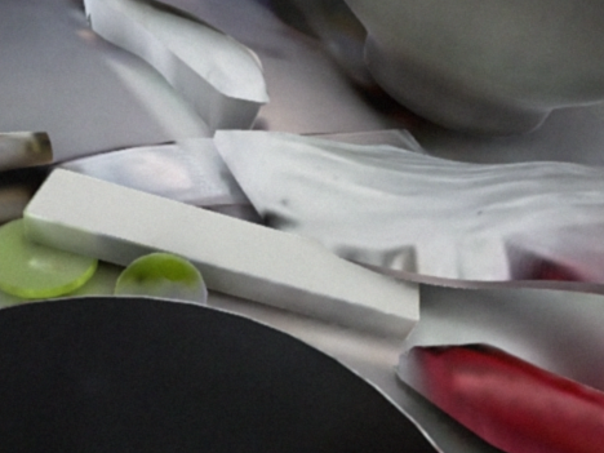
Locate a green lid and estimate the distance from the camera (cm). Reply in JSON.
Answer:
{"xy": [18, 263], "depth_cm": 19.9}

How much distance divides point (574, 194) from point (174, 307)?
7.12 inches

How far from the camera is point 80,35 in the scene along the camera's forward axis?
0.315 meters

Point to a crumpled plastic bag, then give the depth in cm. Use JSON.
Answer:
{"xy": [332, 186], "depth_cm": 23.8}

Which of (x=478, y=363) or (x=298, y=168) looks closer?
(x=478, y=363)

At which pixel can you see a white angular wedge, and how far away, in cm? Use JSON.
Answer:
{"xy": [220, 90], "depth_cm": 25.9}

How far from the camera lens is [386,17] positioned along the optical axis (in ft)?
0.919

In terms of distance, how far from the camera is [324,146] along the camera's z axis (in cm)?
25.9

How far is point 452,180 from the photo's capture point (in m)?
0.246

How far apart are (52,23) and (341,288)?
213 mm

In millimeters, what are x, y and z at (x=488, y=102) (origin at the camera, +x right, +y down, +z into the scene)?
(94, -61, 307)

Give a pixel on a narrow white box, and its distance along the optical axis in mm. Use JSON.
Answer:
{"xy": [62, 209], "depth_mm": 203}

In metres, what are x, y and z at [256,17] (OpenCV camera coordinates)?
(-0.027, -0.124, 0.376)

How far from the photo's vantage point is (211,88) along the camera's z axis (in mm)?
267

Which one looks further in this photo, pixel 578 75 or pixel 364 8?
pixel 364 8

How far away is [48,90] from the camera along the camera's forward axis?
0.905 ft

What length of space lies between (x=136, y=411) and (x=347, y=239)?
6.01 inches

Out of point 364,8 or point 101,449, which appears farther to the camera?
point 364,8

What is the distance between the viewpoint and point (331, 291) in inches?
8.15

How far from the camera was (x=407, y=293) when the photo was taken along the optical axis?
0.216 metres

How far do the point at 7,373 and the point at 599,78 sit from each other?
268 mm
